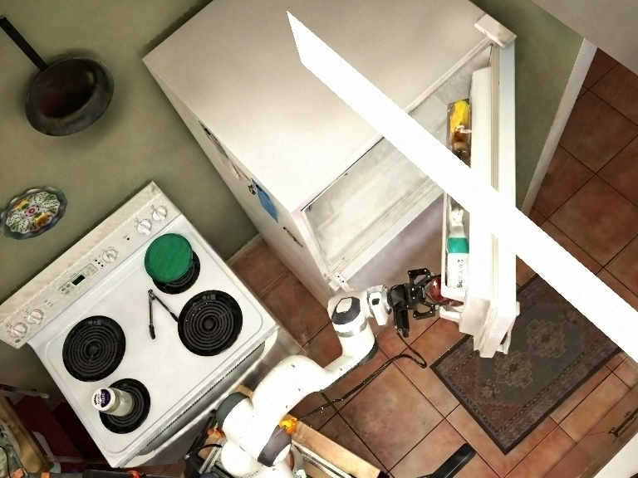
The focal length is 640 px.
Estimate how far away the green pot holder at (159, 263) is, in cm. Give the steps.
Physical span ≈ 19.6 cm
Opposite edges: (149, 275), (187, 240)
Apparent span = √((187 - 149)² + (275 - 240)²) = 52 px
Depth = focal length × physical span / apparent span = 640 × 19.6 / 52 = 241.2 cm
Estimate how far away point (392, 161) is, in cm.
216.1
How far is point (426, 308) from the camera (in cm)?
310.7
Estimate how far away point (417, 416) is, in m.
2.942
